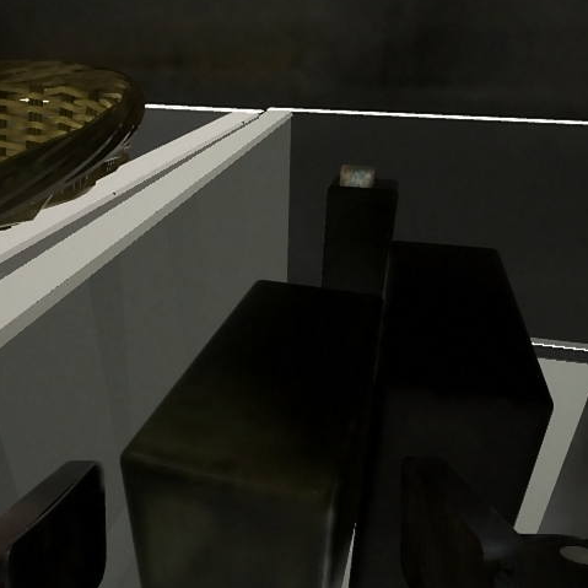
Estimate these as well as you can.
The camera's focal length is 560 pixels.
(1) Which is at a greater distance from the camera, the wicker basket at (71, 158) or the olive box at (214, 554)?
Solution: wicker basket
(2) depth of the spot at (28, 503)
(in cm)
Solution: 7.4
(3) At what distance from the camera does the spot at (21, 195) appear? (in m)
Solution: 0.117
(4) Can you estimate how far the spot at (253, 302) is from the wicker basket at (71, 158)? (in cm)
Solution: 6.2
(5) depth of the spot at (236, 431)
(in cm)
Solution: 11.2
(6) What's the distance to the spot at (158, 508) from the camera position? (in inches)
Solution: 4.2
